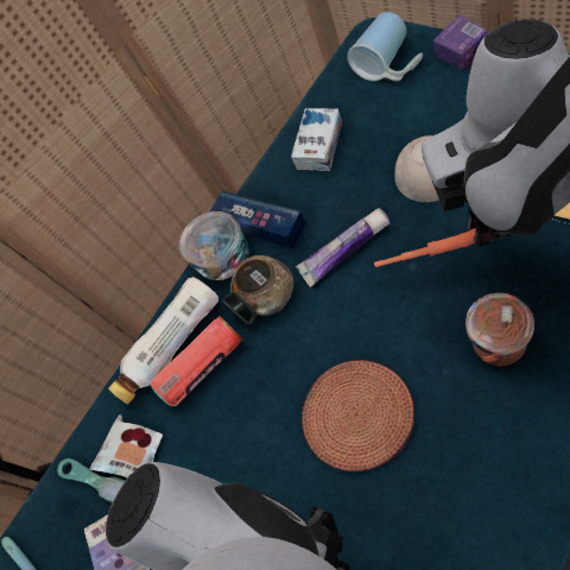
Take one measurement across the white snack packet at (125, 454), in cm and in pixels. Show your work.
Actual size ≈ 7.8 cm
Edge pixels: (116, 474), (139, 425)
Apparent size = √((139 - 116)² + (474 - 425)²) = 54 px
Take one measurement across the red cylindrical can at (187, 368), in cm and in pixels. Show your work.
Actual size ≈ 15.0 cm
Edge pixels: (159, 397), (231, 326)
Apparent size = √((231 - 159)² + (397 - 326)²) = 101 px
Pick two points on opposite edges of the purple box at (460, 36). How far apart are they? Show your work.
Actual size ≈ 8.4 cm
Edge pixels: (447, 61), (469, 20)
Apparent size = √((469 - 447)² + (61 - 20)²) = 47 px
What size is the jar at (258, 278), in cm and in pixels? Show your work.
Actual size ≈ 9.8 cm
Edge pixels: (239, 263), (287, 302)
Apparent size = √((287 - 239)² + (302 - 263)²) = 62 px
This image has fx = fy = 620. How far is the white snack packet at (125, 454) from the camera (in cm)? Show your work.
Distance from the camera = focal length × actual size / apparent size = 620 × 7.8 / 54 = 89.6 cm
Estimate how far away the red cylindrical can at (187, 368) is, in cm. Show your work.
Distance from the camera = focal length × actual size / apparent size = 620 × 15.0 / 101 = 92.1 cm
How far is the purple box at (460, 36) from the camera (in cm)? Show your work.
Distance from the camera = focal length × actual size / apparent size = 620 × 8.4 / 47 = 110.8 cm
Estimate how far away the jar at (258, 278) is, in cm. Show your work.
Distance from the camera = focal length × actual size / apparent size = 620 × 9.8 / 62 = 98.0 cm
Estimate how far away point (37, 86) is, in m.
1.299
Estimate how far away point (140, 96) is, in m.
1.524
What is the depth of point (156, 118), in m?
1.591
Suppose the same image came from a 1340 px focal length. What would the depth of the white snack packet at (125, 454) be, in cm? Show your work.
Distance from the camera = focal length × actual size / apparent size = 1340 × 7.8 / 54 = 193.6 cm
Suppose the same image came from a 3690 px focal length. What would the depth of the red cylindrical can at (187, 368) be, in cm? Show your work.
Distance from the camera = focal length × actual size / apparent size = 3690 × 15.0 / 101 = 548.0 cm
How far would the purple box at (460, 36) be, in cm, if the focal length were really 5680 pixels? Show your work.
Distance from the camera = focal length × actual size / apparent size = 5680 × 8.4 / 47 = 1015.1 cm
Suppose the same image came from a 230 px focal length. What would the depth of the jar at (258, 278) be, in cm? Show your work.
Distance from the camera = focal length × actual size / apparent size = 230 × 9.8 / 62 = 36.4 cm
